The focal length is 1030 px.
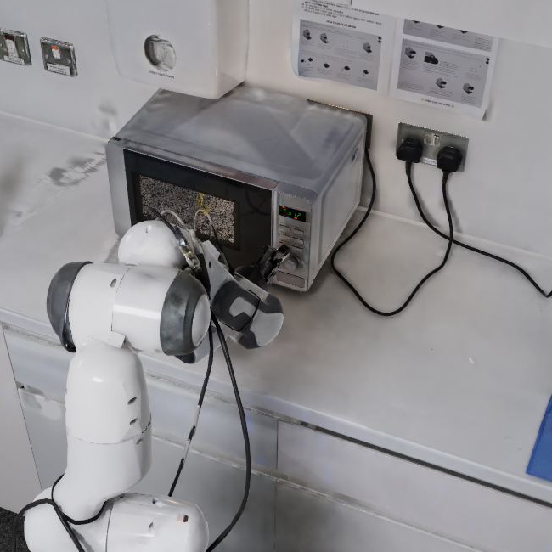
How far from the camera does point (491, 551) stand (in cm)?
195.9

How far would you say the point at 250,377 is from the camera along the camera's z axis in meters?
1.917

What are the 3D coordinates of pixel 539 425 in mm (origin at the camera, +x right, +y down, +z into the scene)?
(468, 265, 1846)

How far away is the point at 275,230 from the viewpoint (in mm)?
1987

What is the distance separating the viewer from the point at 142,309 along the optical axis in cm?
130.0

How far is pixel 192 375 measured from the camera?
1.935 meters

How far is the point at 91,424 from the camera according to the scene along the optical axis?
50.70 inches

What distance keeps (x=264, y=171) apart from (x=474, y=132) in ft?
1.404

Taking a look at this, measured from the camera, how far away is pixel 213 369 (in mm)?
1929

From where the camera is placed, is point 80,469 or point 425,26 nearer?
point 80,469

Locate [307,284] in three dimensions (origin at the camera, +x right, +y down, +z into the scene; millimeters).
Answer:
(63, 18, 2047)

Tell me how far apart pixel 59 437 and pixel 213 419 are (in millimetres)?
455

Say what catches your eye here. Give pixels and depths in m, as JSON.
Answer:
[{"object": "socket", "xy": [413, 132], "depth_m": 2.096}, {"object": "black plug", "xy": [447, 162], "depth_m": 2.083}]

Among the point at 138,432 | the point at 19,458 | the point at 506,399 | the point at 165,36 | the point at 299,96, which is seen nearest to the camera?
the point at 138,432

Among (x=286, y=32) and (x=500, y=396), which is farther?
(x=286, y=32)

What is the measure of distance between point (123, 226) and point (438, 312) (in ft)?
2.207

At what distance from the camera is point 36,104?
2463 millimetres

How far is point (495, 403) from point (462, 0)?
73.0cm
